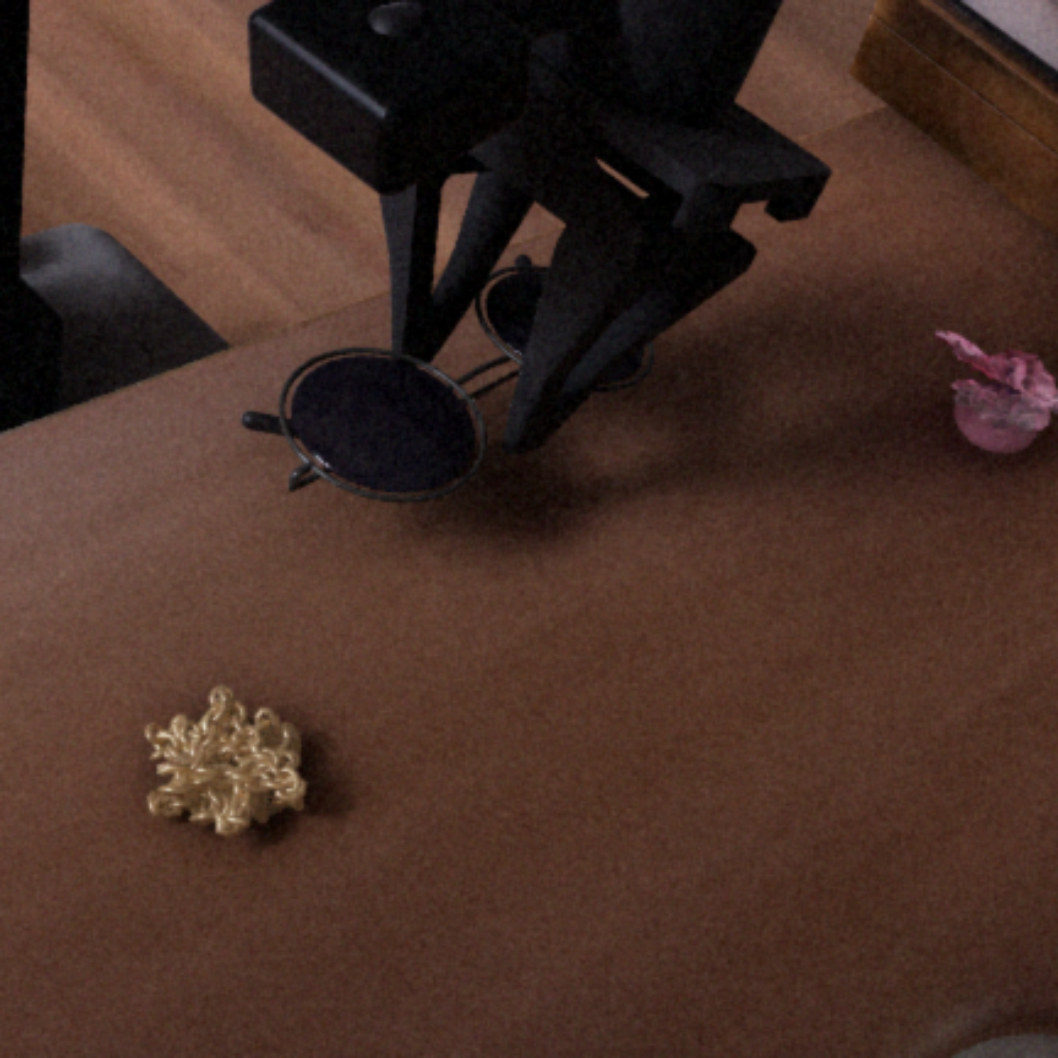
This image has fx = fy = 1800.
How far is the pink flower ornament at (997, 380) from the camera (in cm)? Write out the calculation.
Real span ≈ 3.2 cm
Edge pixels: (957, 424), (1025, 352)
Span in pixels = sqrt((1025 - 957)^2 + (424 - 352)^2) = 99 px
Depth = focal length * real span / span in pixels = 1800 * 3.2 / 99 = 58.2 cm
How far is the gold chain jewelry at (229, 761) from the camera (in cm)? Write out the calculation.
Real span ≈ 3.0 cm
Edge pixels: (159, 764), (301, 758)
Span in pixels = sqrt((301 - 159)^2 + (764 - 758)^2) = 142 px
Depth = focal length * real span / span in pixels = 1800 * 3.0 / 142 = 38.0 cm
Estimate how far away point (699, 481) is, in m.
0.52
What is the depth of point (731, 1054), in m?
0.39
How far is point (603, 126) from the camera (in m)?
0.41
